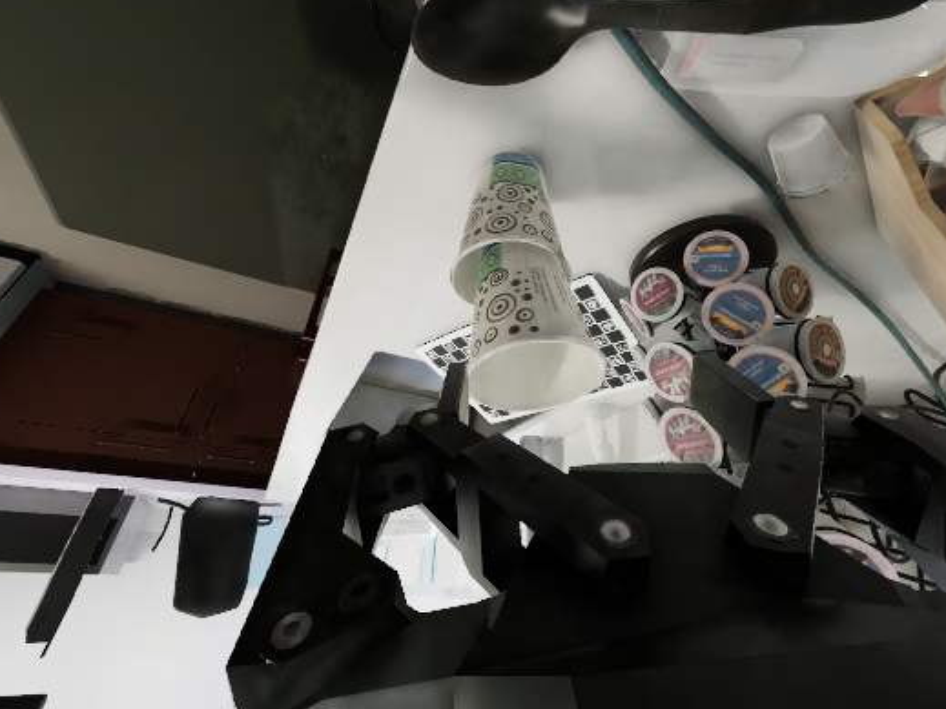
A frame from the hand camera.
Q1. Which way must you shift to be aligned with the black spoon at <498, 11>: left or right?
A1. From what I can see, left.

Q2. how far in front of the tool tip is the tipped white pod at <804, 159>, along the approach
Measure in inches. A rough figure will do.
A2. It's 6 inches.

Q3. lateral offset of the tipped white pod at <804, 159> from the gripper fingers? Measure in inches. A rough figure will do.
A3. From here, 8 inches to the right.

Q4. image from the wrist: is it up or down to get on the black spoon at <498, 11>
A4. Up from the camera's view.

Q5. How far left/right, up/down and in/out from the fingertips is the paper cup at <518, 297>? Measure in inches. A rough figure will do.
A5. Move 1 inch to the left, 0 inches up and 3 inches forward.

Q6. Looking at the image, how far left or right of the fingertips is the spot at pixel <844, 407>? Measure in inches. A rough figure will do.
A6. Approximately 9 inches to the right.

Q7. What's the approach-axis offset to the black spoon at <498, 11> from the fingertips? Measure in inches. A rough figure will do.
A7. About 5 inches.

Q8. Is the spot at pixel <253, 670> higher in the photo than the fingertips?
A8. No.

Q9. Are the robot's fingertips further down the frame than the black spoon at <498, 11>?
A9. Yes.

